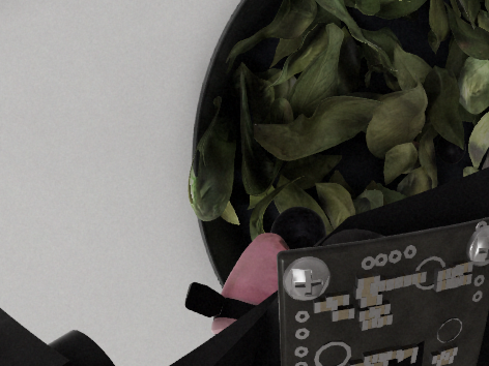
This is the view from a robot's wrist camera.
Estimate how far from the lens the loose leaf located at x=332, y=113 is. I need it in mm.
Answer:
Approximately 166 mm.
